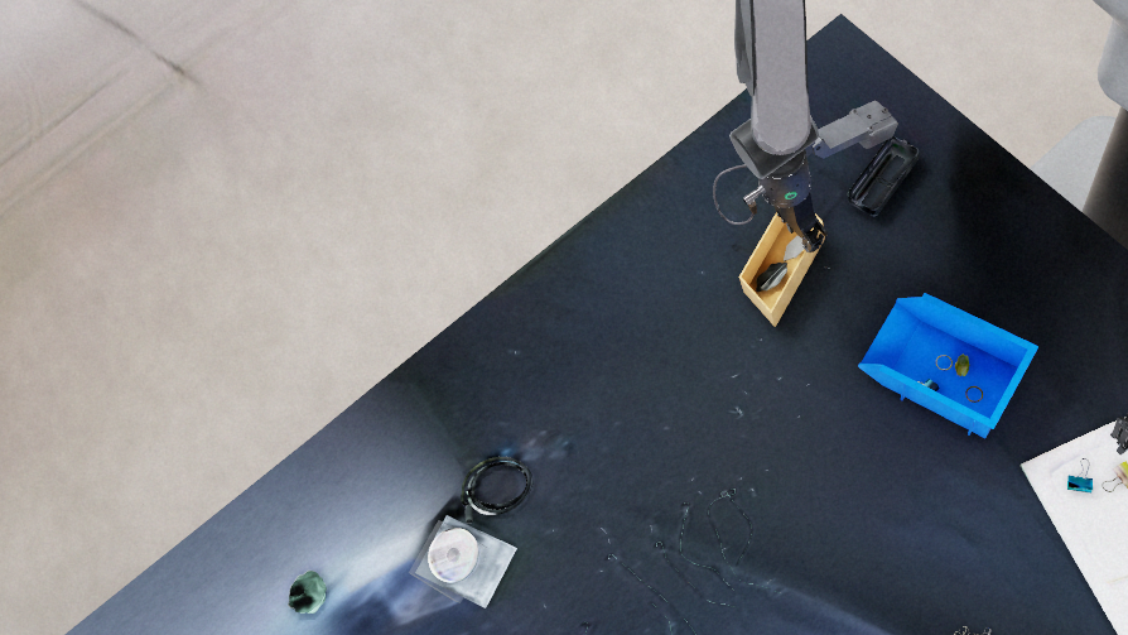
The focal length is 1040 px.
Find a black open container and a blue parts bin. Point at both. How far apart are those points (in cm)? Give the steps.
Black open container: at (893, 168), depth ≈ 140.4 cm
Blue parts bin: at (941, 325), depth ≈ 128.8 cm
Offset across the image ≈ 20.9 cm
Depth offset = 140.4 − 128.8 = 11.6 cm
Distance = √(offset across the image² + depth offset²) = √(20.9² + 11.6²) = 23.9 cm
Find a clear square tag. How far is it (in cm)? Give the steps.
Location: (447, 548)
Edges: (425, 543), (499, 582)
Size in the image = √((499 − 425)² + (582 − 543)²) = 84 px
Actual size ≈ 11.0 cm
Depth = focal length × actual size / size in the image = 1040 × 11.0 / 84 = 136.2 cm
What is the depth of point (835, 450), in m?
1.284
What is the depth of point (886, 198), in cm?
136.8
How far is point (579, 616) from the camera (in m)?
1.281
